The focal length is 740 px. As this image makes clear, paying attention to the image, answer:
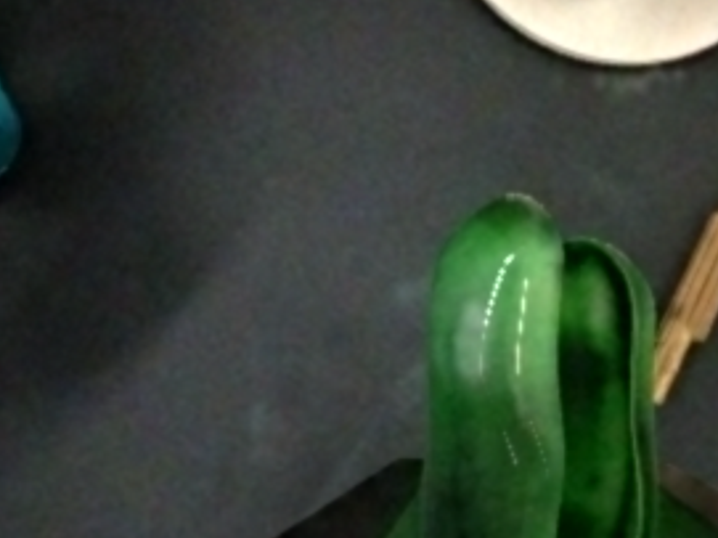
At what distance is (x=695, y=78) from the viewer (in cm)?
24.6

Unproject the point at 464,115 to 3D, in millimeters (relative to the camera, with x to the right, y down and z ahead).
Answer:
(37, -50, 247)

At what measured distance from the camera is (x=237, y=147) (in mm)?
249

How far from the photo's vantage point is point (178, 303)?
24.4cm

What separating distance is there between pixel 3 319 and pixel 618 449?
0.204 meters

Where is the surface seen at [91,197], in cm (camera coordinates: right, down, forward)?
(-8.1, -2.1, 24.8)

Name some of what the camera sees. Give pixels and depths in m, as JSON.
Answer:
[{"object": "green toy vegetable", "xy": [510, 430], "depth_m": 0.092}, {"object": "light brown sticks", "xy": [711, 258], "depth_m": 0.232}]

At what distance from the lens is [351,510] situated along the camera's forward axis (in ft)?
0.271

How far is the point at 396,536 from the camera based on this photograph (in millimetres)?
79

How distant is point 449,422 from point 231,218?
16.2 cm

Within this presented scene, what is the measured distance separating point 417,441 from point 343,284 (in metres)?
0.056

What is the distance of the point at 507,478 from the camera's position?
0.301 ft

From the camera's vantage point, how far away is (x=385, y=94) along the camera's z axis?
249 mm

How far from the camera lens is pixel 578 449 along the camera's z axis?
0.345 ft
